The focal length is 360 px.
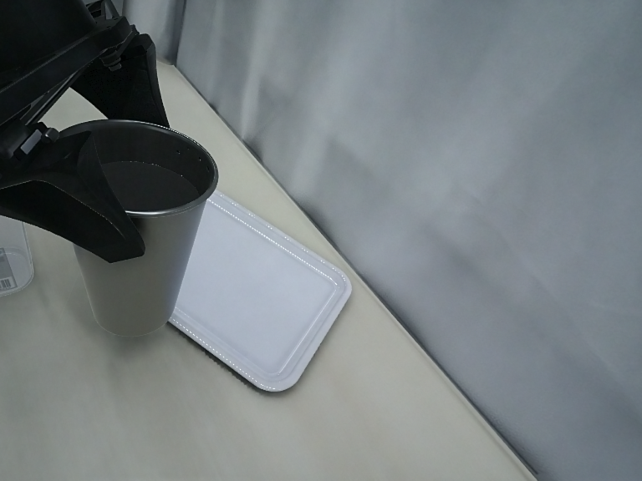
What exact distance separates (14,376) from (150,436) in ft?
0.385

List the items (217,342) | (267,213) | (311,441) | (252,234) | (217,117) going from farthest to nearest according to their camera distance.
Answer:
1. (217,117)
2. (267,213)
3. (252,234)
4. (217,342)
5. (311,441)

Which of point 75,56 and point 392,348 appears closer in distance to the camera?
point 75,56

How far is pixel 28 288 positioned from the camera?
0.323 metres

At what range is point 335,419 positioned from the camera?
341 mm

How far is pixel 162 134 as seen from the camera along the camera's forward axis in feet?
0.773

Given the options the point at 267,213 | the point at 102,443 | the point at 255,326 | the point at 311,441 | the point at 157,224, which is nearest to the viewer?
the point at 157,224

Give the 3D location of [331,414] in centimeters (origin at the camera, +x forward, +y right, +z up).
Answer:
(34.3, 0.9, -16.7)

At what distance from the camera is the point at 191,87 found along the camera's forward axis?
2.331 ft

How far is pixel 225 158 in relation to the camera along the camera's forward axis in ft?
1.898

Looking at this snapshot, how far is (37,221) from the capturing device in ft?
0.497

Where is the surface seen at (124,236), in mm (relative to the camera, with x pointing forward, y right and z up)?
(172, -97, 2)

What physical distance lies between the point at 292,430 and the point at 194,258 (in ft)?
0.702

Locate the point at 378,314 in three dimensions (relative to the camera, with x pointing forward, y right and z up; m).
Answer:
(0.455, 0.071, -0.094)

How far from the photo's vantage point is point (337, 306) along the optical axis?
0.423 metres

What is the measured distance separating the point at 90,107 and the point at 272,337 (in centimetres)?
47.5

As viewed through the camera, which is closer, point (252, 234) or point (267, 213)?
point (252, 234)

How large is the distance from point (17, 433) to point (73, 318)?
0.098 m

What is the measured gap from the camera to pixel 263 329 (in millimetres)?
379

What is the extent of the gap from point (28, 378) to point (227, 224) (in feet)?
0.850

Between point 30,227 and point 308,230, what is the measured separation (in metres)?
0.329

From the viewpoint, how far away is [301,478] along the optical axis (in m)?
0.296

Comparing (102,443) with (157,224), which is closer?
(157,224)
